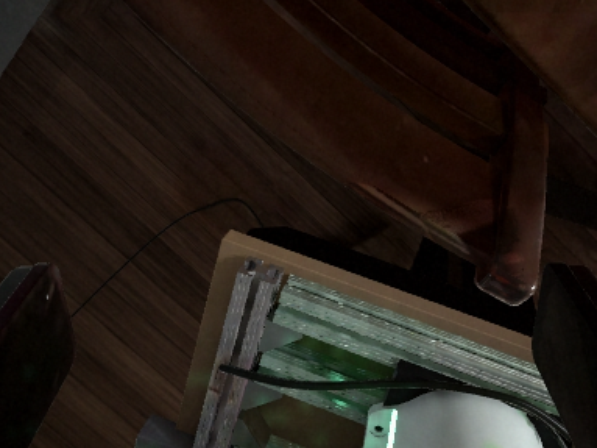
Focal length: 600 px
Estimate how far from the lens the spot at (574, 344) is.
3.6 in
Which sits closer to the camera, the spot at (136, 353) or the chair located at (420, 163), in this frame?
the chair located at (420, 163)
Camera-to-spot at (516, 184) range?
15.6 in
Which has the lower depth value, the spot at (233, 94) or the spot at (533, 136)?
the spot at (233, 94)
Depth estimate for the spot at (505, 395), please.
20.9 in
is the spot at (360, 292) further away than 40 in from cam
True or false?
false
Determine the distance from the spot at (505, 395) to the chair located at (420, 163).
10.2 in
